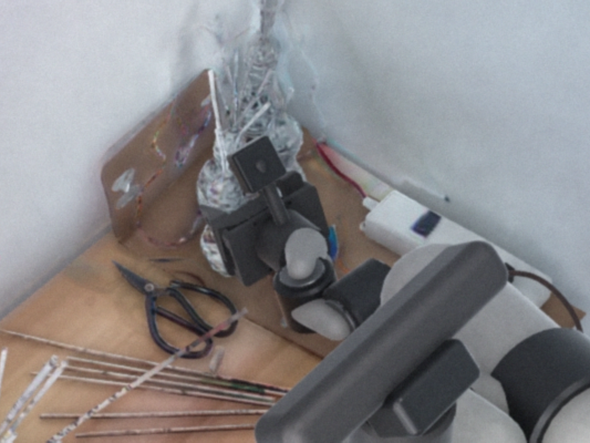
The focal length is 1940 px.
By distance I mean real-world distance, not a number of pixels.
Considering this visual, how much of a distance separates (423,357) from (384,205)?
37.92 inches

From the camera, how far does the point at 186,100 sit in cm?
203.8

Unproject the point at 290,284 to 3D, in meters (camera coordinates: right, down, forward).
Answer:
(-0.004, 0.056, 1.755)

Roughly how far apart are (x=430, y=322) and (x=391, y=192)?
3.190 feet

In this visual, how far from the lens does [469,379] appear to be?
41.82 inches

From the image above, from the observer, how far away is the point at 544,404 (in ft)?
3.947

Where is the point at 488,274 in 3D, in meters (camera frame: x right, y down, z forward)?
(0.108, 0.029, 1.088)

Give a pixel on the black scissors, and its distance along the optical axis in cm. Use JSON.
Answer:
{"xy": [149, 308], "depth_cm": 195.4}

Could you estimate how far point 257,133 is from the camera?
2.092m

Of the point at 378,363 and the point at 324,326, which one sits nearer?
the point at 378,363

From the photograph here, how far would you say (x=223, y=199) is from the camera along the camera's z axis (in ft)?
6.320

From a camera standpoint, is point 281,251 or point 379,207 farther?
point 379,207

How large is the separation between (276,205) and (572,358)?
0.635 meters

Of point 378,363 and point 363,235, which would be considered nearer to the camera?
point 378,363

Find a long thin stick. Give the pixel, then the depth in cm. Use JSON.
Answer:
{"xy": [252, 401], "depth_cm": 188.1}

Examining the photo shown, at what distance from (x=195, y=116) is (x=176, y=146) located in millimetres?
39

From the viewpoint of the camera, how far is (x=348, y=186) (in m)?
2.069

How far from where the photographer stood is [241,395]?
74.29 inches

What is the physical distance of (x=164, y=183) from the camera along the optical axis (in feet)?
6.754
